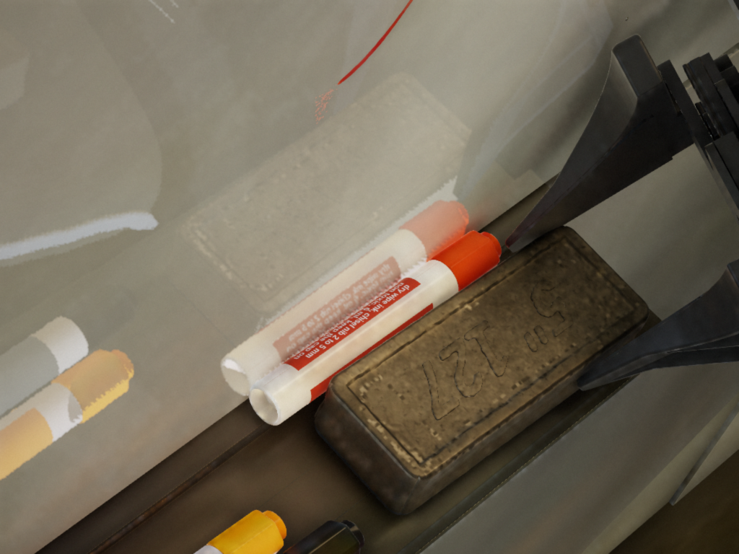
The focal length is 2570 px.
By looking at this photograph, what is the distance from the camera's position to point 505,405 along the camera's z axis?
91.7cm

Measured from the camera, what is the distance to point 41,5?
0.563 meters

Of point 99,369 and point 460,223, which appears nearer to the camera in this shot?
point 99,369

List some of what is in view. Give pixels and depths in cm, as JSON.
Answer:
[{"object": "eraser", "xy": [545, 330], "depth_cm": 94.0}]

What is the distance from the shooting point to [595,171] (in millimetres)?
922

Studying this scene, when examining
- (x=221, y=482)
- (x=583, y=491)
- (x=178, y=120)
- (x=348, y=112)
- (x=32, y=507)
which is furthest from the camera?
(x=583, y=491)

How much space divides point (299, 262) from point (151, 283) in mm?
99

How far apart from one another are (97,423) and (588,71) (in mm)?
236

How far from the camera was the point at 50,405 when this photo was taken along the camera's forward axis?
29.93 inches

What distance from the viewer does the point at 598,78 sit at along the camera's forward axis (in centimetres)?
94.4

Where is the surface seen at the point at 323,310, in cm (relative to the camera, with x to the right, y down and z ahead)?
(-1.6, 1.2, 90.0)

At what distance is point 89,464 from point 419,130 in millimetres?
152

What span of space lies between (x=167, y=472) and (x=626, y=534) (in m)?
1.137

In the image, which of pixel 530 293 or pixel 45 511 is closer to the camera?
pixel 45 511

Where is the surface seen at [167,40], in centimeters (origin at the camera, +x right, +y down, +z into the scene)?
(-4.9, -5.8, 62.7)

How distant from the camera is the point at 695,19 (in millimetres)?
984

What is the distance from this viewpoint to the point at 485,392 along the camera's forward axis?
919 mm

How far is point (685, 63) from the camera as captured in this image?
102.2 cm
